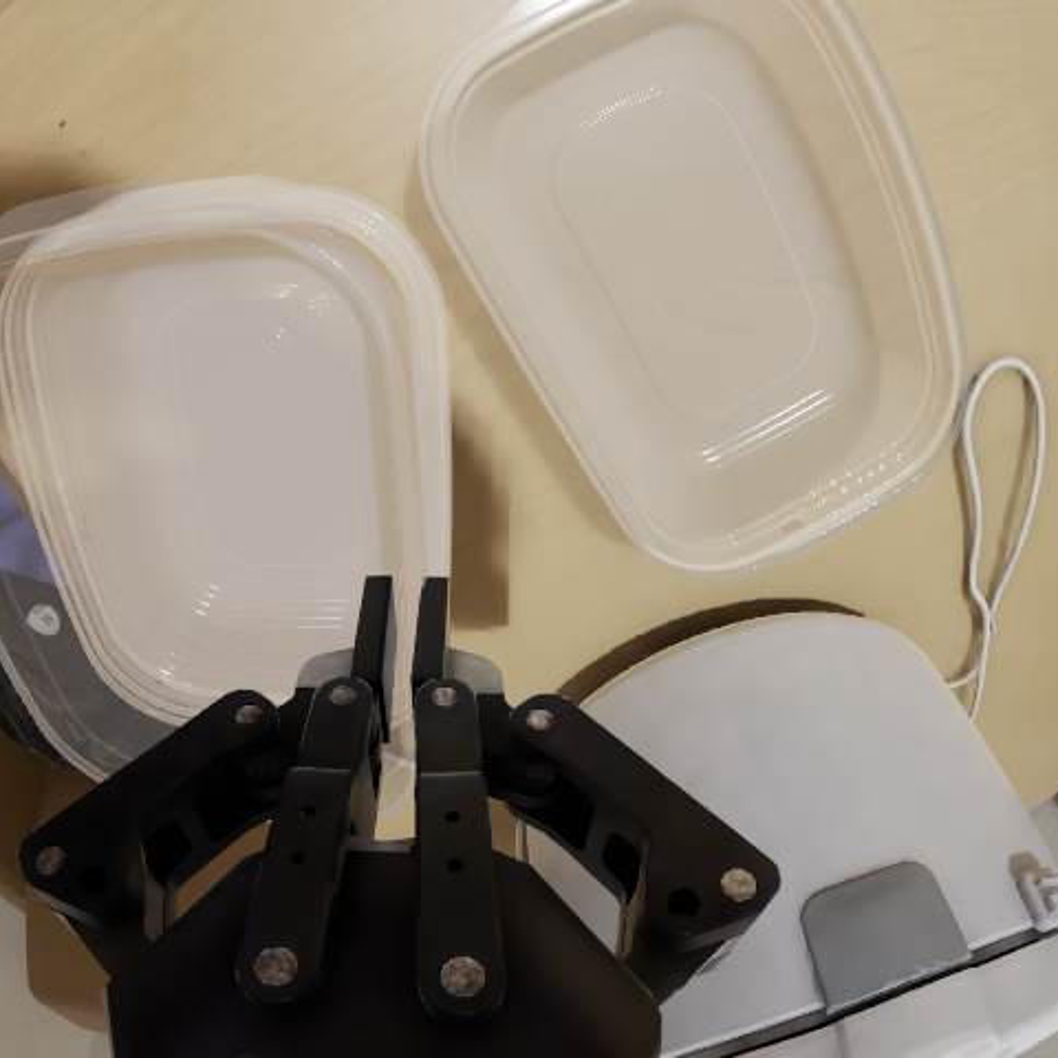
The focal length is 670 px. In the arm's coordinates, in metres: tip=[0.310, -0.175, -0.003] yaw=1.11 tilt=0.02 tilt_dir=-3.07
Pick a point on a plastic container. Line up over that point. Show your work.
Plastic container: pixel (818, 311)
Spot straight below the gripper: (420, 502)
Gap right in the picture ≈ 0.155 m
Gap up in the picture ≈ 0.059 m
Picture right, in the arm's axes = (cos(yaw), sin(yaw)) = (cos(1.11), sin(1.11)) = (0.445, 0.896)
Picture up, in the arm's axes = (-sin(yaw), cos(yaw)) = (-0.896, 0.445)
Move = gap right × picture right + gap up × picture up = 0.155 × (0.445, 0.896) + 0.059 × (-0.896, 0.445) = (0.016, 0.165) m
Goal = tip + move = (0.310, -0.175) + (0.016, 0.165) = (0.326, -0.010) m
Length of the move = √(0.016² + 0.165²) = 0.166 m
Lined up already (within 0.02 m)? 0.166 ≥ 0.02, so no
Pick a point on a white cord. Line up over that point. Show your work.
White cord: pixel (975, 554)
Spot straight below the gripper: (420, 502)
Gap right in the picture ≈ 0.294 m
Gap up in the picture ≈ -0.057 m
Picture right, in the arm's axes = (cos(yaw), sin(yaw)) = (cos(1.11), sin(1.11)) = (0.445, 0.896)
Picture up, in the arm's axes = (-sin(yaw), cos(yaw)) = (-0.896, 0.445)
Move = gap right × picture right + gap up × picture up = 0.294 × (0.445, 0.896) + (-0.057) × (-0.896, 0.445) = (0.182, 0.238) m
Goal = tip + move = (0.310, -0.175) + (0.182, 0.238) = (0.492, 0.063) m
Length of the move = √(0.182² + 0.238²) = 0.300 m
Lined up already (within 0.02 m)? 0.300 ≥ 0.02, so no
